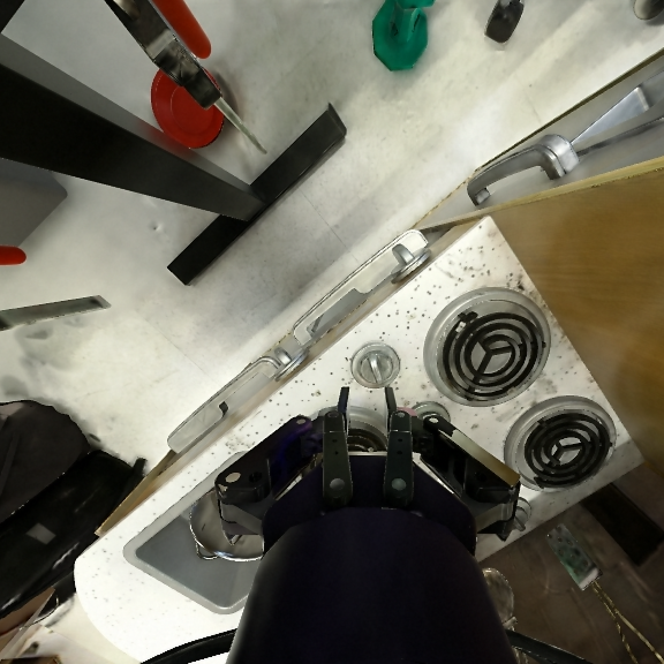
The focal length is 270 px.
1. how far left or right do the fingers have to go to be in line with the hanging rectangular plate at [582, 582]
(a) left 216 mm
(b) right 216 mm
b
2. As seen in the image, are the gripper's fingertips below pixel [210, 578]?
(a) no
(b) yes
a
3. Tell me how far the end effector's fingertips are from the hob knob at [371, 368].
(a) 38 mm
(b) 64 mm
b
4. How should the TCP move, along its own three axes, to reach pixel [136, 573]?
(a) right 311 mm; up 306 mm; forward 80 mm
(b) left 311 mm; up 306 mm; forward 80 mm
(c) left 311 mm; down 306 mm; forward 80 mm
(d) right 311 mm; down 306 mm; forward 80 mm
c
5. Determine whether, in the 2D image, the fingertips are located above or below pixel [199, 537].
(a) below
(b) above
b
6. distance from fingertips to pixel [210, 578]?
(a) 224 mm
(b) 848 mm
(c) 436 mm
c
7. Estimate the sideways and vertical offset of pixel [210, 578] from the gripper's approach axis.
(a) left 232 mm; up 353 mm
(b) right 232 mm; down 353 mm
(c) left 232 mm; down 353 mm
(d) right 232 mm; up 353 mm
c
